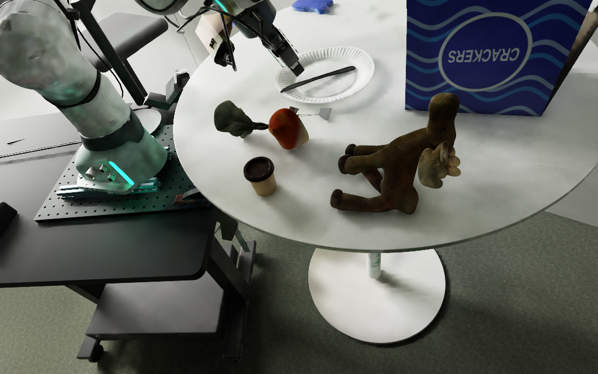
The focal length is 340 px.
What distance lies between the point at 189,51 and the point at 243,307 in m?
1.701

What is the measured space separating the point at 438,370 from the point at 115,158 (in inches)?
52.20

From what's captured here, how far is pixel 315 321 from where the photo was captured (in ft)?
4.888

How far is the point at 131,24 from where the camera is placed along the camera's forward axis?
1.749 meters

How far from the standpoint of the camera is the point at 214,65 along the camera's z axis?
909 mm

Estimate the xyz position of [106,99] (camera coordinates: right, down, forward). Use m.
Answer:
(-0.377, -0.171, 0.664)

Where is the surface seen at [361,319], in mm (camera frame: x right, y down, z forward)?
(268, 564, 1446)

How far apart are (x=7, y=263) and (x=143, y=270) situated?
1.152 ft

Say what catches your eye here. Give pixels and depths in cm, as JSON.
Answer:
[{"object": "brown plush animal", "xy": [398, 163], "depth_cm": 46.4}, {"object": "leafy toy", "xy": [280, 124], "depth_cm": 59.3}, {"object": "black knife", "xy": [347, 68], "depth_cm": 77.8}, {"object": "tan lidded container", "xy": [268, 188], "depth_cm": 57.0}]

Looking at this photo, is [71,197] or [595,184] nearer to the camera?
[71,197]

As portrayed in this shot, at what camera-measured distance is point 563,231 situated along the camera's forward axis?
155.5 cm

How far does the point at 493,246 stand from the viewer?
1568 mm

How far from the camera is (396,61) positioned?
774 mm

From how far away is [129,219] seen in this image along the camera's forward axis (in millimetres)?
785

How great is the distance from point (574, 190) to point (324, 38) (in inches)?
52.27

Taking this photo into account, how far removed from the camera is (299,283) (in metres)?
1.618

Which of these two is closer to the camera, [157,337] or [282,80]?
[282,80]

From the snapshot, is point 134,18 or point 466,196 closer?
point 466,196
